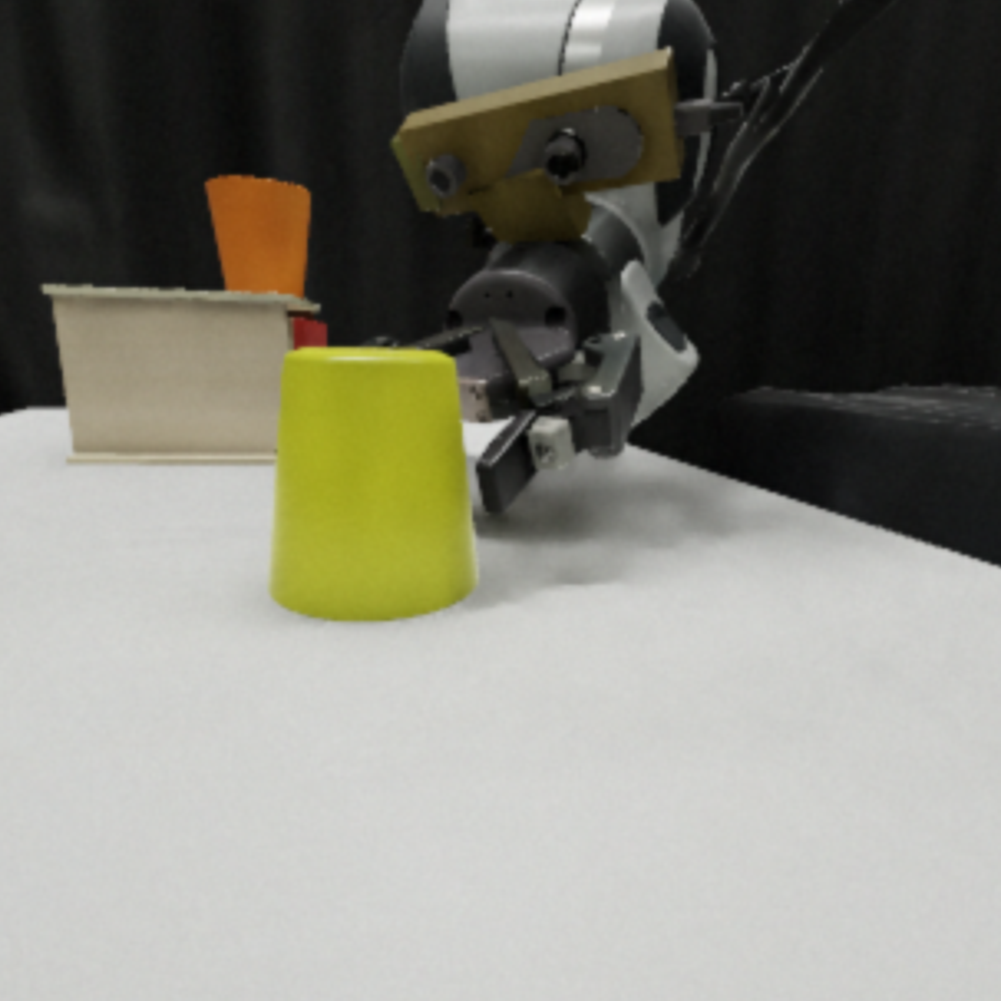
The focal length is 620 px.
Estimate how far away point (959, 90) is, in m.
1.177
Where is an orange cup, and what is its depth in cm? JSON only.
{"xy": [265, 232], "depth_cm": 46.9}
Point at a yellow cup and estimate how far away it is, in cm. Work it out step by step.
Position in the image: (368, 536)
Edge pixels: (373, 347), (373, 620)
Apparent size = 620 - 347 = 273 px
Physical size ≈ 8.5 cm
Distance = focal length × physical size / apparent size = 620 × 8.5 / 273 = 19.3 cm
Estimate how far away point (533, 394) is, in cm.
23.3
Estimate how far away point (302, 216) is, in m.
0.488
